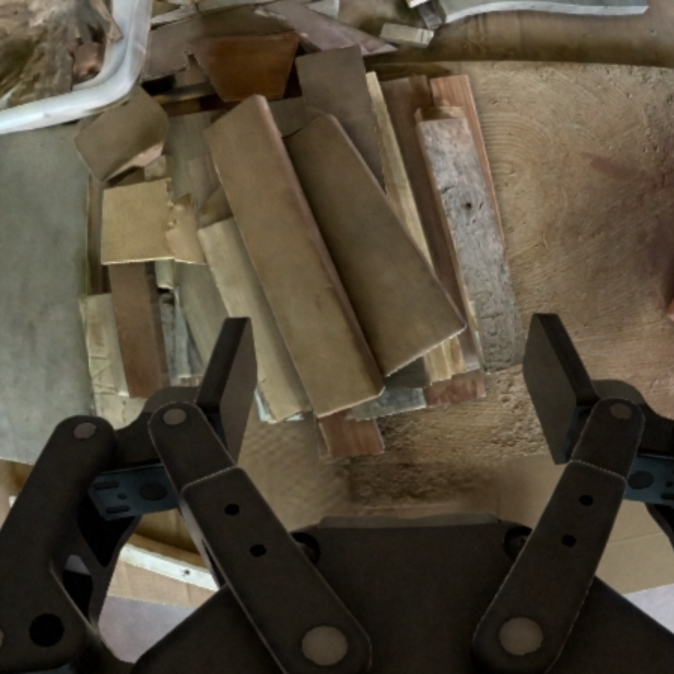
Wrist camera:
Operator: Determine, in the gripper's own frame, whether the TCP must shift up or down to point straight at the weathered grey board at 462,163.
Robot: down
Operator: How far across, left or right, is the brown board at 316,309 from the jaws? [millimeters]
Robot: 43 millimeters to the left
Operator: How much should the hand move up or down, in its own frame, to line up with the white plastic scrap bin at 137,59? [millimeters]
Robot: 54 millimeters up
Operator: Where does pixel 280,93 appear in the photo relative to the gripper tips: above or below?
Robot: above
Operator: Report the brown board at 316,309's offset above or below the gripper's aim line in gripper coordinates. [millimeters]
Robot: 127 millimeters down
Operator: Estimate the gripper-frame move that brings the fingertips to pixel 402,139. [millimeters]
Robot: 29 millimeters to the right, 36 millimeters down, 370 millimeters forward
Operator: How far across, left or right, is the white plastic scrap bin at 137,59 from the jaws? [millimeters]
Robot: 209 millimeters to the left
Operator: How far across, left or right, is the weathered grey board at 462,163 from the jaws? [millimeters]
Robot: 79 millimeters to the right
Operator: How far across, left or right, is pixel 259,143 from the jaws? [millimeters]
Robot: 88 millimeters to the left
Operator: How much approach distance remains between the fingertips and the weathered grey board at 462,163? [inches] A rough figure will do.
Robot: ~13 inches
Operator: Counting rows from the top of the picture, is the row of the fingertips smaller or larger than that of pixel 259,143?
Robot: larger
